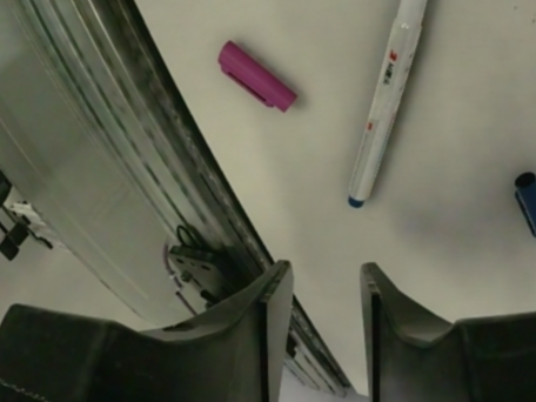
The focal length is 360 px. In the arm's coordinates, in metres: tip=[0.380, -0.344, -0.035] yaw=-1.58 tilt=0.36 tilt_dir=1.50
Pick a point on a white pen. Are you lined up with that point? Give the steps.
White pen: pixel (390, 95)
Where the gripper would land: (359, 184)
Offset right in the picture ≈ 0.012 m
Offset up in the picture ≈ 0.051 m
Picture right, in the arm's axes = (cos(yaw), sin(yaw)) = (cos(-1.58), sin(-1.58)) = (-0.009, -1.000)
Picture up, in the arm's axes = (-sin(yaw), cos(yaw)) = (1.000, -0.009)
Move = offset right · picture right + offset up · picture up = 0.012 · (-0.009, -1.000) + 0.051 · (1.000, -0.009) = (0.051, -0.012) m
New position = tip + move = (0.380, -0.344) + (0.051, -0.012) = (0.431, -0.356) m
Distance to move = √(0.051² + (-0.012)²) = 0.052 m
Lined up (within 0.02 m)? 0.052 ≥ 0.02, so no
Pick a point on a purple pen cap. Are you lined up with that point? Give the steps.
Purple pen cap: pixel (246, 69)
Where the gripper would land: (359, 184)
Offset right in the picture ≈ -0.053 m
Offset up in the picture ≈ 0.056 m
Picture right, in the arm's axes = (cos(yaw), sin(yaw)) = (cos(-1.58), sin(-1.58)) = (-0.009, -1.000)
Picture up, in the arm's axes = (-sin(yaw), cos(yaw)) = (1.000, -0.009)
Move = offset right · picture right + offset up · picture up = -0.053 · (-0.009, -1.000) + 0.056 · (1.000, -0.009) = (0.056, 0.052) m
New position = tip + move = (0.380, -0.344) + (0.056, 0.052) = (0.436, -0.292) m
Distance to move = √(0.056² + 0.052²) = 0.076 m
Lined up (within 0.02 m)? 0.076 ≥ 0.02, so no
